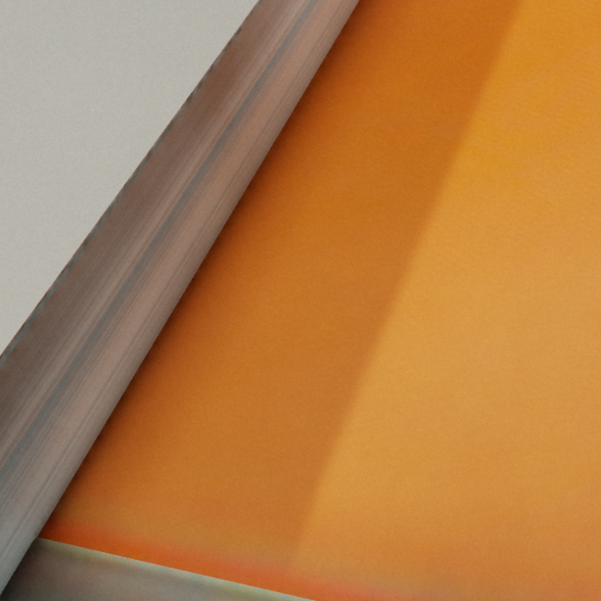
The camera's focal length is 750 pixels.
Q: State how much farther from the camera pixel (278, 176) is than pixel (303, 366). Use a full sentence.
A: The depth of pixel (278, 176) exceeds that of pixel (303, 366) by 2.9 centimeters.
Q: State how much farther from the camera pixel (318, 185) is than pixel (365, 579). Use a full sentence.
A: The depth of pixel (318, 185) exceeds that of pixel (365, 579) by 5.0 centimeters.
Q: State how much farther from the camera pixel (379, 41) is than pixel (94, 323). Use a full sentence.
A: The depth of pixel (379, 41) exceeds that of pixel (94, 323) by 7.8 centimeters.
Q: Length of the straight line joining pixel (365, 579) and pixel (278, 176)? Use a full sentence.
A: Measured in 3D, the distance from pixel (365, 579) to pixel (278, 176) is 9.3 centimeters.
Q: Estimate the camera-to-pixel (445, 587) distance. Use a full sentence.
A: The estimated depth of pixel (445, 587) from the camera is 12.3 centimeters.
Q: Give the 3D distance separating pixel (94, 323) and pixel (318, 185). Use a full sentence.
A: A straight line from pixel (94, 323) to pixel (318, 185) would be 6.9 centimeters long.
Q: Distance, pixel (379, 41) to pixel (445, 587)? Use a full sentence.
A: In the real scene, pixel (379, 41) and pixel (445, 587) are separated by 14.2 centimeters, point to point.
